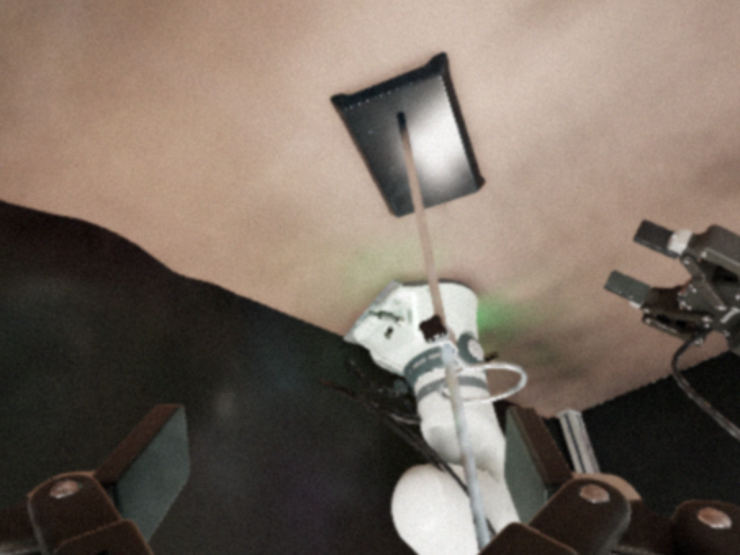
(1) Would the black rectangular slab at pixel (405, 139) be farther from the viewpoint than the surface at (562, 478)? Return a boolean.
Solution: true
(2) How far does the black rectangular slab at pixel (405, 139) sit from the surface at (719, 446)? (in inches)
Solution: 41.2 in
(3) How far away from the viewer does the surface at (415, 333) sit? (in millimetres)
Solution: 853 mm
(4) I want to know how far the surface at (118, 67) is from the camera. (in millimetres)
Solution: 580 mm
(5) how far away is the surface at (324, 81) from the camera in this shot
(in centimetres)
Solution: 61.6 cm
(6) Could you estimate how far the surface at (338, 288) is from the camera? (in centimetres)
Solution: 91.7 cm
